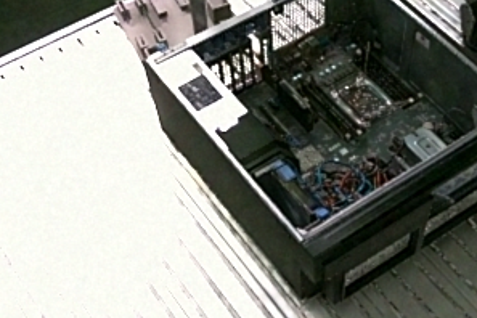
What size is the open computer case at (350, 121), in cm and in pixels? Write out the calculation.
True span ≈ 49.3 cm
Edges: (257, 5), (443, 236)
Span in the image = √((443 − 257)² + (236 − 5)²) = 297 px
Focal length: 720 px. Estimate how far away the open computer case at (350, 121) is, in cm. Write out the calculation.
Distance = focal length × true span ÷ span in the image = 720 × 49.3 ÷ 297 = 119.5 cm
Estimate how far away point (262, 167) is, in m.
1.04
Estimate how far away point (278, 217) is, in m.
0.98
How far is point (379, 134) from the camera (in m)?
1.24
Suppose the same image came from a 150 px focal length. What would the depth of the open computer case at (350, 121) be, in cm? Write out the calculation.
Distance = focal length × true span ÷ span in the image = 150 × 49.3 ÷ 297 = 24.9 cm
